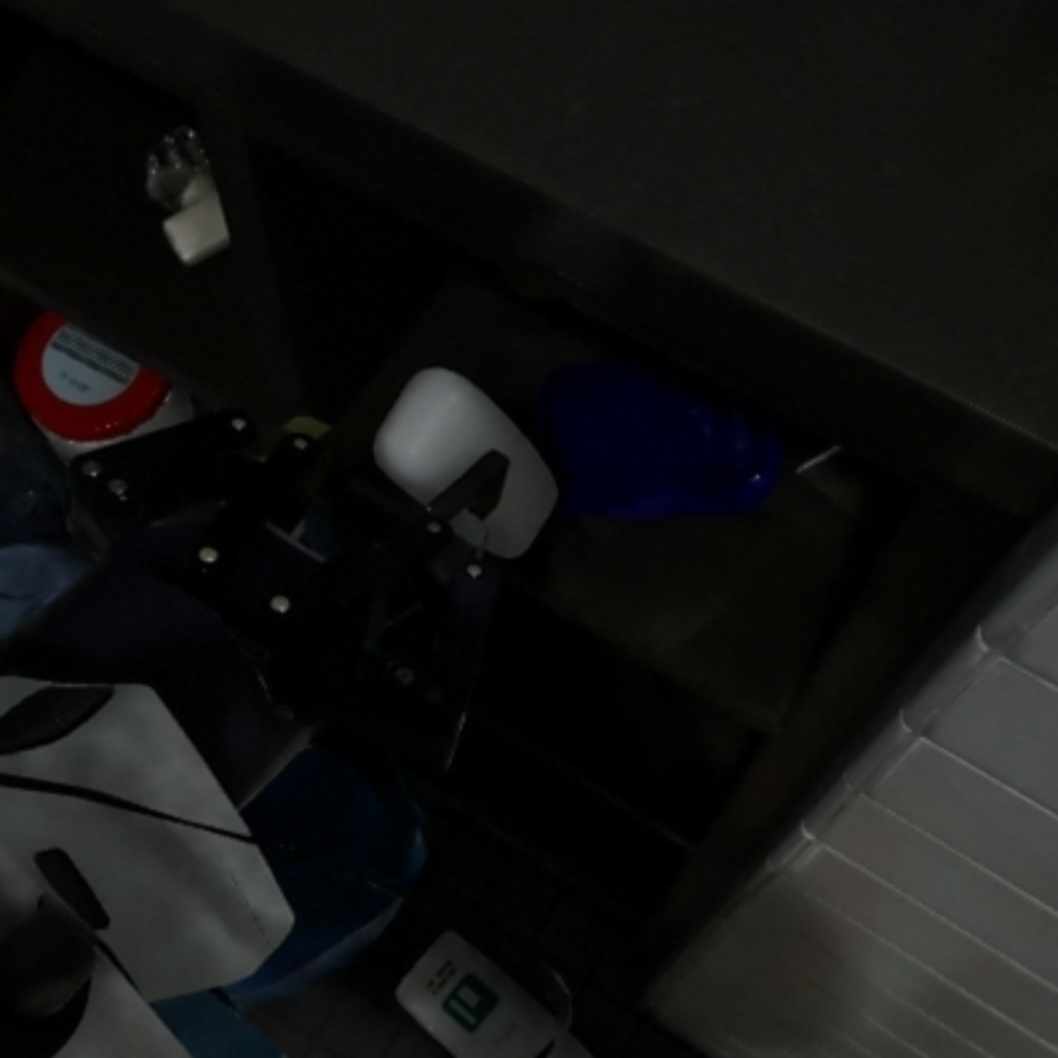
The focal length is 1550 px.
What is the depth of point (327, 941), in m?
1.11
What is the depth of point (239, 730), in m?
0.38
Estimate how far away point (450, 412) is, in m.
0.45
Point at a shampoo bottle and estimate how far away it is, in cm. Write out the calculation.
Position in the image: (484, 995)
Opposite edges: (441, 1044), (510, 975)
Size in pixels = sqrt((510 - 441)^2 + (1044 - 975)^2) = 98 px
Physical size ≈ 7.3 cm
Distance = focal length * physical size / size in pixels = 1550 * 7.3 / 98 = 115.5 cm
